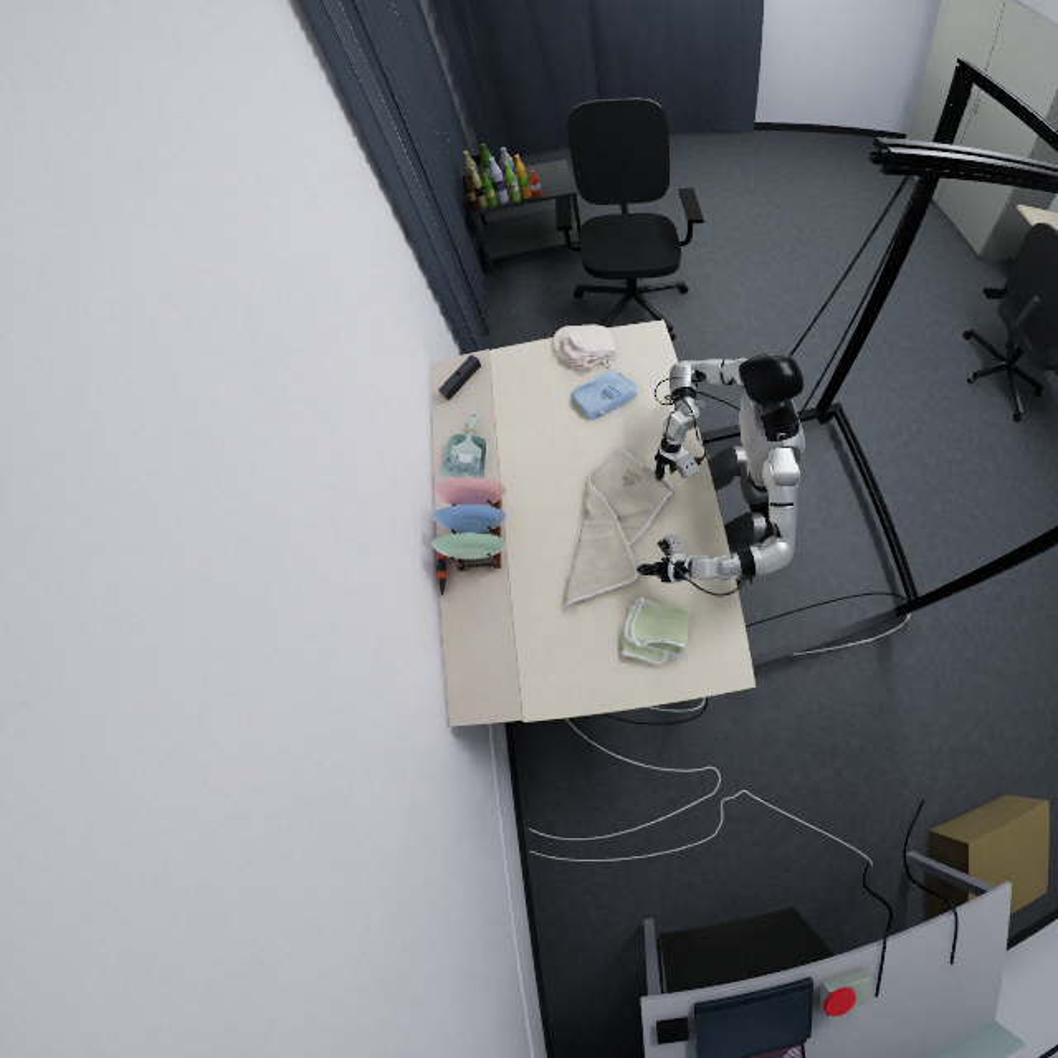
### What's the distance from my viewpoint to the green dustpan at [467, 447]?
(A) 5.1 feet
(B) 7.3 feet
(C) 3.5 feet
A

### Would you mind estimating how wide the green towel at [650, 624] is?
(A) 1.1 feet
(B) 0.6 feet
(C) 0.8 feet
B

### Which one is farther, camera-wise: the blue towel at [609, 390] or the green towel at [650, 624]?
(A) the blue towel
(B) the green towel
A

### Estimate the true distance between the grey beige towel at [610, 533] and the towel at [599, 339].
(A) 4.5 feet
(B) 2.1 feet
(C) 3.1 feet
B

